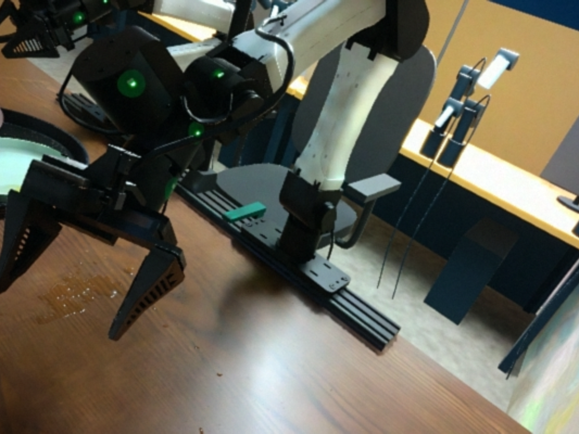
Distance from camera to the spot at pixel (204,228) minus distance to the spot at pixel (321,361): what is it?
(1) 118 millimetres
(2) 76 millimetres
(3) 183 millimetres
(4) 285 millimetres
(3)
distance from camera to the spot at pixel (50,158)?
(1) 625 millimetres
(2) 141 millimetres
(3) 1316 millimetres
(4) 297 millimetres
(4)
how far away is the spot at pixel (130,208) from the camera in this shot
(1) 351 millimetres
(2) 1635 millimetres
(3) 757 millimetres
(1)
In this picture, how far from the camera is the spot at pixel (211,1)?
(1) 531 millimetres
(2) 872 millimetres
(2)
From where this photo was taken, how far away is the spot at pixel (113,377)?
(1) 457 millimetres
(2) 227 millimetres
(1)
What depth does the camera see the spot at pixel (68,381) at?
(1) 438 millimetres
(2) 200 millimetres
(1)
